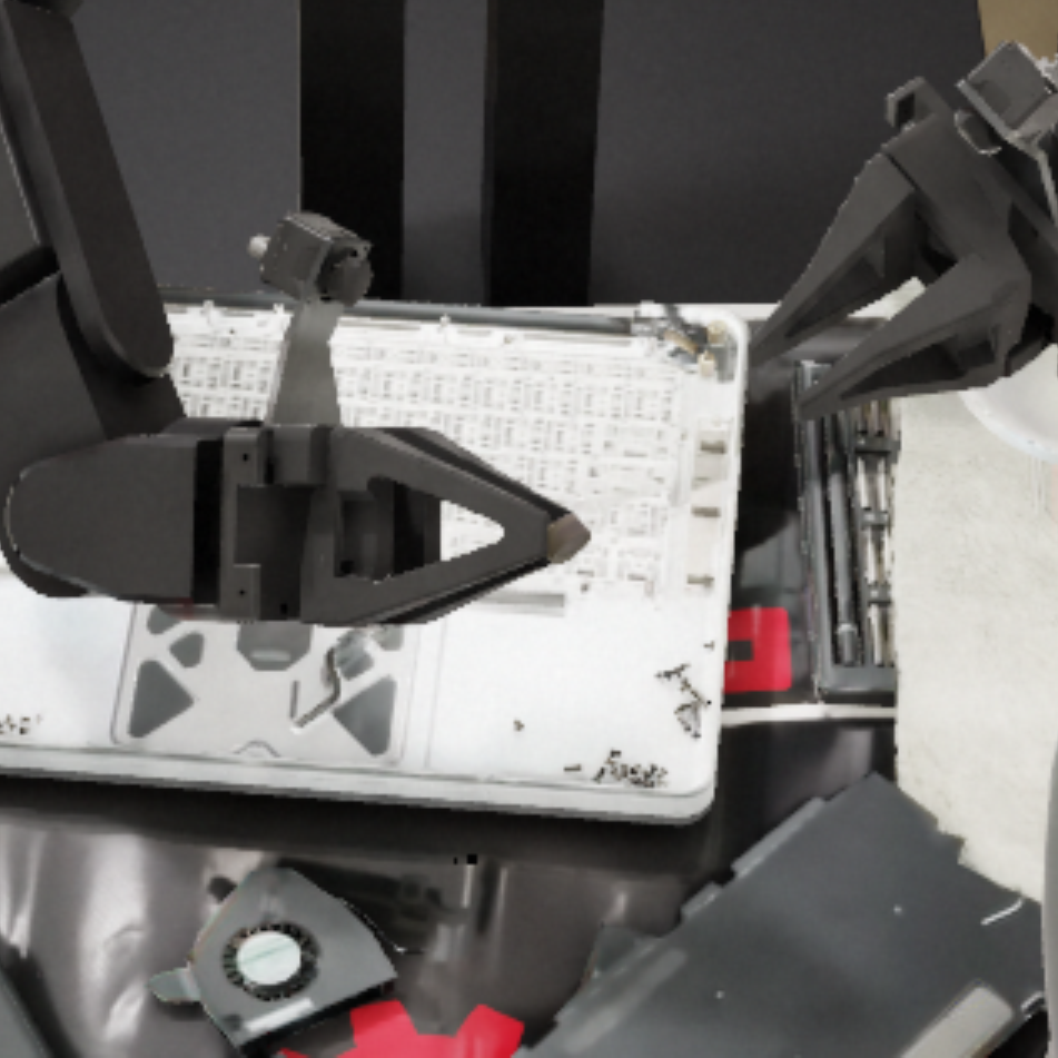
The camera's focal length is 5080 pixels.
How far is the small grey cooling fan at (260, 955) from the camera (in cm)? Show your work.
Real size ≈ 5.6 cm
Endpoints: (213, 912), (329, 1019)
Size in pixels = √((329 − 213)² + (1019 − 912)²) = 158 px
Distance = focal length × real size ÷ size in pixels = 5080 × 5.6 ÷ 158 = 180.1 cm
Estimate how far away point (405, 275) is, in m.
2.63
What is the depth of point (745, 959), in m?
1.76
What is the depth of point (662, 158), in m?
2.69
